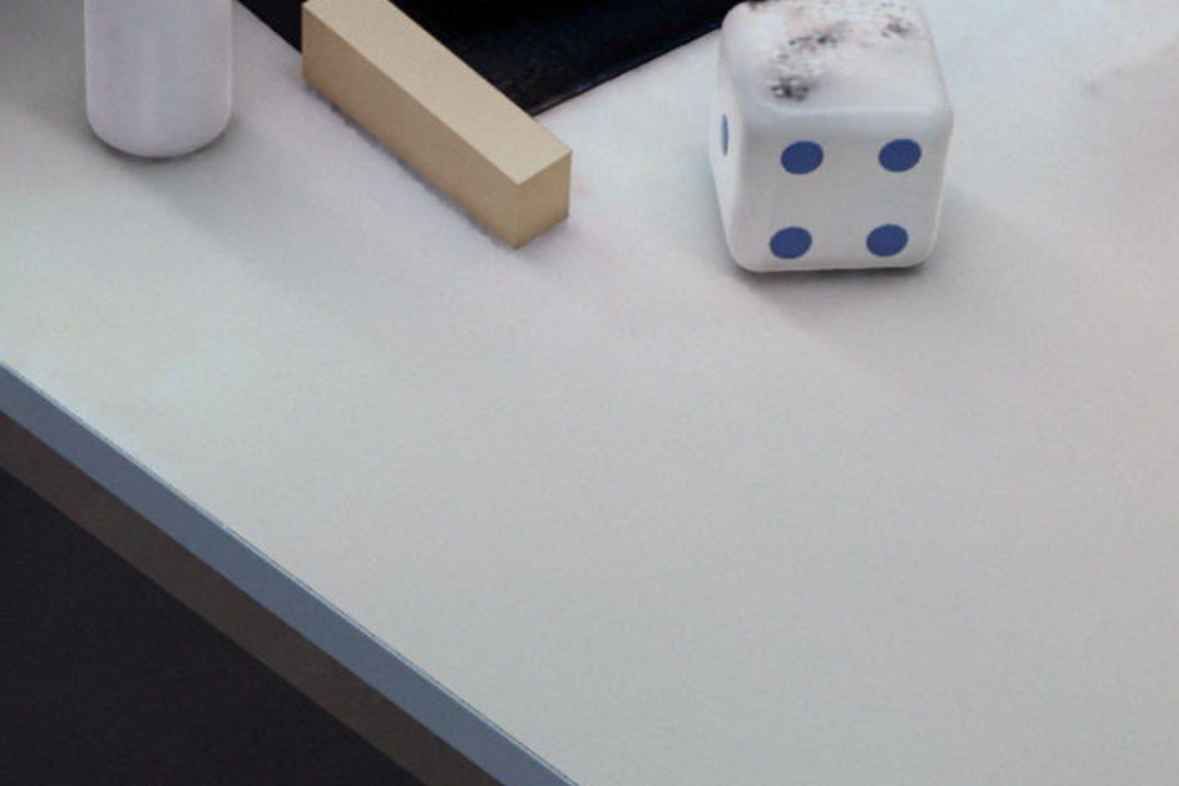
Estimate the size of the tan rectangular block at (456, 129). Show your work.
Real size ≈ 14.5 cm
Endpoints: (302, 3), (565, 218)
Apparent size = sqrt((565 - 302)^2 + (218 - 3)^2) = 340 px
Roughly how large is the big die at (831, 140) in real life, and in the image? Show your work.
Real size ≈ 10.7 cm
Endpoints: (828, 0), (834, 268)
Apparent size = sqrt((834 - 828)^2 + (268 - 0)^2) = 268 px
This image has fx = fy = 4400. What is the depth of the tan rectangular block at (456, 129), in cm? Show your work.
Distance from the camera = focal length * real size / apparent size = 4400 * 14.5 / 340 = 187.6 cm
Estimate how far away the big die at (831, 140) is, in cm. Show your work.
Distance from the camera = focal length * real size / apparent size = 4400 * 10.7 / 268 = 175.7 cm
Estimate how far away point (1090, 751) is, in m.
1.561
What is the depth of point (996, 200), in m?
1.797
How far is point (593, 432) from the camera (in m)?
1.668
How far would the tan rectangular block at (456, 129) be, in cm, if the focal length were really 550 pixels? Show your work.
Distance from the camera = focal length * real size / apparent size = 550 * 14.5 / 340 = 23.5 cm
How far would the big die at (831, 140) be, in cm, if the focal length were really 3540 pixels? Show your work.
Distance from the camera = focal length * real size / apparent size = 3540 * 10.7 / 268 = 141.3 cm
